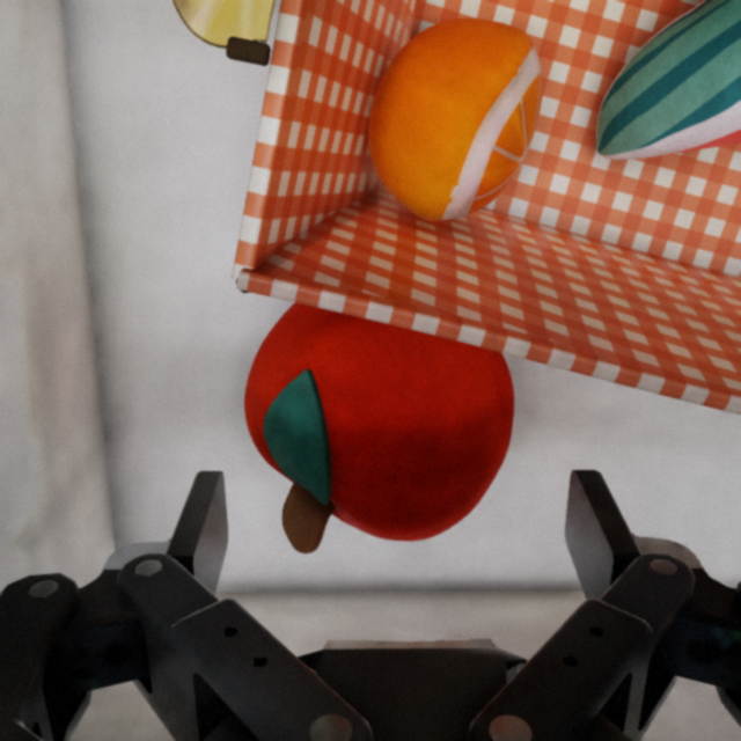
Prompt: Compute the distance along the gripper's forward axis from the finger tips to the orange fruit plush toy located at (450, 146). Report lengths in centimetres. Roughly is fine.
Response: 2

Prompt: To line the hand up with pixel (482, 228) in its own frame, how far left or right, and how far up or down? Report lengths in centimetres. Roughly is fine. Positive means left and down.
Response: (-3, -6)

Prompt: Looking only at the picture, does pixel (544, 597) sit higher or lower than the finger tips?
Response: lower

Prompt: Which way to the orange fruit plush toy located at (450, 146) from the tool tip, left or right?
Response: right

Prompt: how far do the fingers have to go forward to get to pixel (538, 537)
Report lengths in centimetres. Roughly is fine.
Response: 7

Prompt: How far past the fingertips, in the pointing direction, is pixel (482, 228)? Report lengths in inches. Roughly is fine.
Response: 2

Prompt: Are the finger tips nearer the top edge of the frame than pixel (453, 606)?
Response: yes

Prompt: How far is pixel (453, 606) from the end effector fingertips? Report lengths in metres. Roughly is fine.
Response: 0.10

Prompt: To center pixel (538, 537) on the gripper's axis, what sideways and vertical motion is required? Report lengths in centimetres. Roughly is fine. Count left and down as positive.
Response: (-6, 6)

